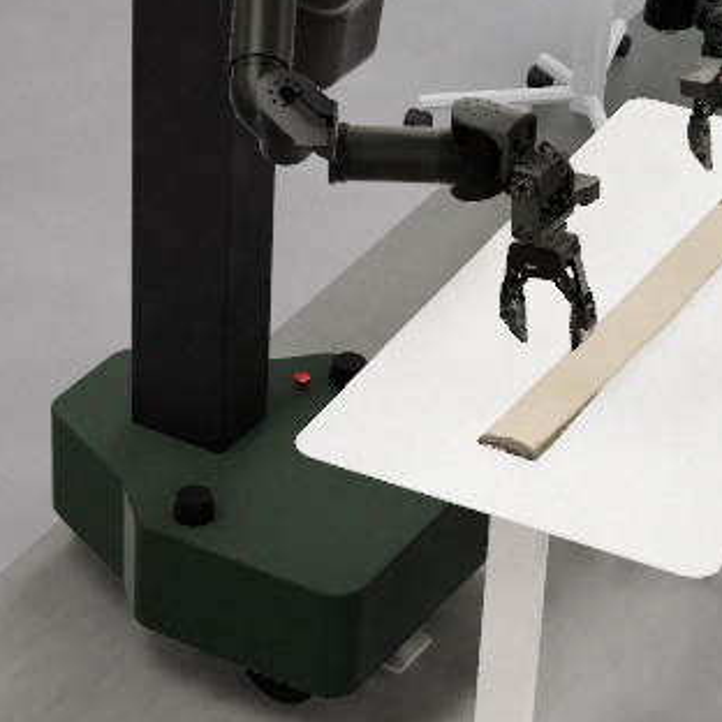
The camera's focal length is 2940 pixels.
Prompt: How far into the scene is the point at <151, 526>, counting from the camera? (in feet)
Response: 14.8

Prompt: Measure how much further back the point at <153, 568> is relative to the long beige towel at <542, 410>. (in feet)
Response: 2.0

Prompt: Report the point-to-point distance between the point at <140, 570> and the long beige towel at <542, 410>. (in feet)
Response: 2.9

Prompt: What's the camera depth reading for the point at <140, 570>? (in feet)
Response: 15.0

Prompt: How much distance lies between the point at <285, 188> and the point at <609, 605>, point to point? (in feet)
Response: 4.9

